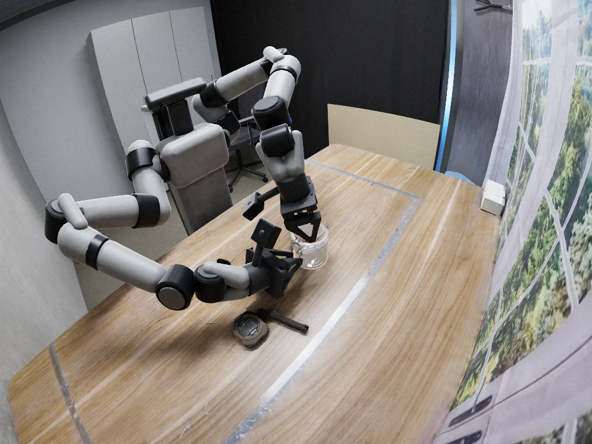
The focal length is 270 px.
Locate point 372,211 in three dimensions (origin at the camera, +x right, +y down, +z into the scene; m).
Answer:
(0.215, -0.029, 0.728)

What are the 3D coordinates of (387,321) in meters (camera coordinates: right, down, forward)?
(0.174, 0.190, 0.462)

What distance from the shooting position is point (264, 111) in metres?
0.44

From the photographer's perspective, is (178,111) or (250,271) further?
(178,111)

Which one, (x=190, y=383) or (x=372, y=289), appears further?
(x=372, y=289)

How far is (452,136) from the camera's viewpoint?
1.76 metres

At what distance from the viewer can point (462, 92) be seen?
151.8cm

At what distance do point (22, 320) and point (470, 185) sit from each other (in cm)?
175.2

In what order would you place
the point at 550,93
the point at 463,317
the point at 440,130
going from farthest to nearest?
the point at 440,130 > the point at 463,317 > the point at 550,93

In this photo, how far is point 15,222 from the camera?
932 mm

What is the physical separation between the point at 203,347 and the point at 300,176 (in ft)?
1.21

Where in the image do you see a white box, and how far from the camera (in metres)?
(491, 203), 0.653 metres

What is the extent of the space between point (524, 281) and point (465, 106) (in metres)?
1.84

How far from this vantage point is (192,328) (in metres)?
0.48

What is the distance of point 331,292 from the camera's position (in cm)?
53.2

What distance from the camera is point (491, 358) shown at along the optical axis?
0.27 metres

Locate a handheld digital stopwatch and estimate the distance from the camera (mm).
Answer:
[251, 326], 463 mm

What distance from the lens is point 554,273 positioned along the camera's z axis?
7.34 inches

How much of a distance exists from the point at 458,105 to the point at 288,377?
80.94 inches
